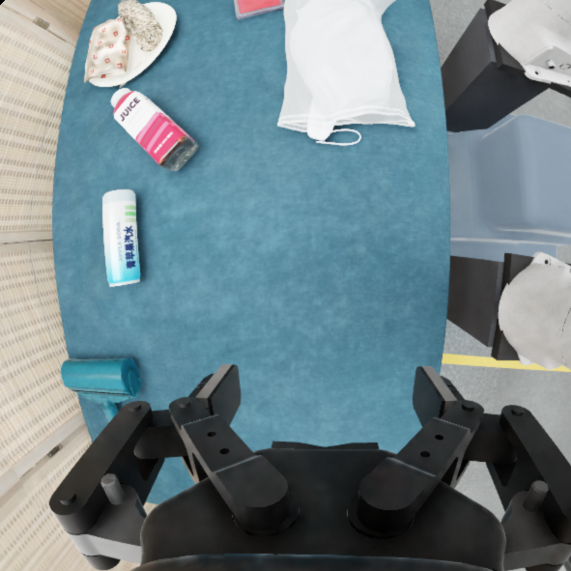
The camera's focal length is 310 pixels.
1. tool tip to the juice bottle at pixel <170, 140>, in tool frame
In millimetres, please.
left: 216 mm / up: 220 mm / forward: 254 mm
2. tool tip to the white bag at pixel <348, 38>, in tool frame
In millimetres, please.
right: 27 mm / up: 356 mm / forward: 241 mm
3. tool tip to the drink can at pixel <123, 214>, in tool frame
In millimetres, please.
left: 304 mm / up: 125 mm / forward: 265 mm
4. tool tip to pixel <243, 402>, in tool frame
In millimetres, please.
left: 138 mm / down: 190 mm / forward: 304 mm
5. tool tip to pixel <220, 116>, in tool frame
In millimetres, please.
left: 163 mm / up: 270 mm / forward: 312 mm
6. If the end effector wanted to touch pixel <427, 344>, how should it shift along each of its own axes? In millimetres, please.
right: 154 mm / down: 85 mm / forward: 304 mm
